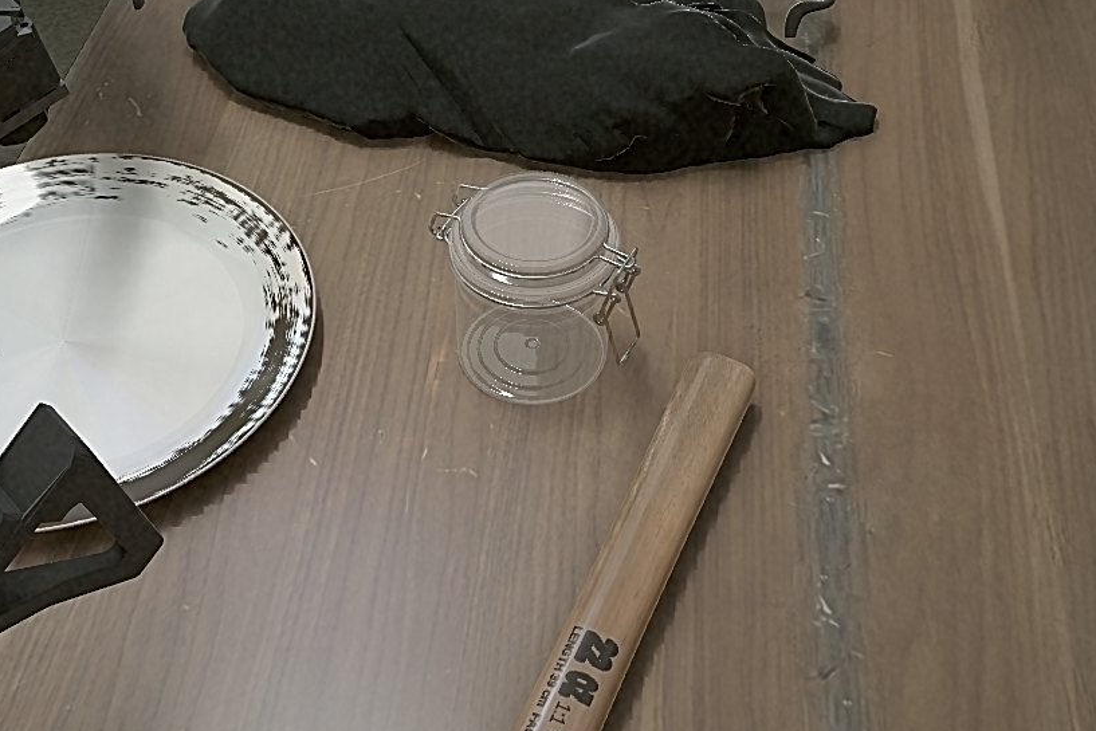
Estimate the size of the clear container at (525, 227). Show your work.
Real span ≈ 11.1 cm
Opposite edges: (517, 173), (570, 396)
Span in the image = √((570 − 517)² + (396 − 173)²) = 229 px
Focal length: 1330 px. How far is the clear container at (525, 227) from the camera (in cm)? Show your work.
Distance from the camera = focal length × real span / span in the image = 1330 × 11.1 / 229 = 64.5 cm
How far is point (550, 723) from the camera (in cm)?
51.5
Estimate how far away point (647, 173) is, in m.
0.765
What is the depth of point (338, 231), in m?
0.740
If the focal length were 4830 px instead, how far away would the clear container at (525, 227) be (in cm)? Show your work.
Distance from the camera = focal length × real span / span in the image = 4830 × 11.1 / 229 = 234.1 cm
